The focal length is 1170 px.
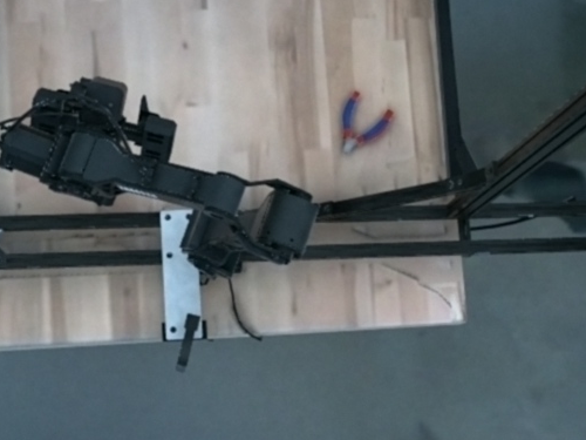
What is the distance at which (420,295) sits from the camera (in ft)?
5.684

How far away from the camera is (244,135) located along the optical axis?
1.747 meters

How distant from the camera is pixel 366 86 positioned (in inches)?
70.25

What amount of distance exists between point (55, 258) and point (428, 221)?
0.549 metres

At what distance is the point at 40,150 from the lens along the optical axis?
4.660ft

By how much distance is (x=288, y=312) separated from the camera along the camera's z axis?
1705 mm

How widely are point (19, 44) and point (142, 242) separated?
346 mm

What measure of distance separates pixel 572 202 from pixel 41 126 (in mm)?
791

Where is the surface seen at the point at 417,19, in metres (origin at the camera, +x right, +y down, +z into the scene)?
(0.193, -0.310, 1.815)

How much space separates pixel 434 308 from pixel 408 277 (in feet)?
0.194

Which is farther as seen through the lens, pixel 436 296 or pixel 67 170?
pixel 436 296

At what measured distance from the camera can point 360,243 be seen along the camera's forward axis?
171.7 cm

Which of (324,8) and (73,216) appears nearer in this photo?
(73,216)

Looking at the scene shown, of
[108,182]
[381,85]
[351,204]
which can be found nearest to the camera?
[108,182]

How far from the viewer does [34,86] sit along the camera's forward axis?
5.657 feet

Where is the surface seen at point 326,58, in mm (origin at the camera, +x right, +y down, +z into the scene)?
(51, -246, 1786)

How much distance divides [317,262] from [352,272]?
0.054 meters

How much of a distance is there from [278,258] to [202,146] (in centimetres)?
43.9

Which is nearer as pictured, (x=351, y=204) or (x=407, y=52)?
(x=351, y=204)

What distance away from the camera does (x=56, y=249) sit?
5.521 feet

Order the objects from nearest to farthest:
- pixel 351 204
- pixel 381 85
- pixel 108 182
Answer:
1. pixel 108 182
2. pixel 351 204
3. pixel 381 85

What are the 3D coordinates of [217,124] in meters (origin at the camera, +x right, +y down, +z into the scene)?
(-0.112, -0.141, 1.746)

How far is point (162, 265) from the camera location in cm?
169.6
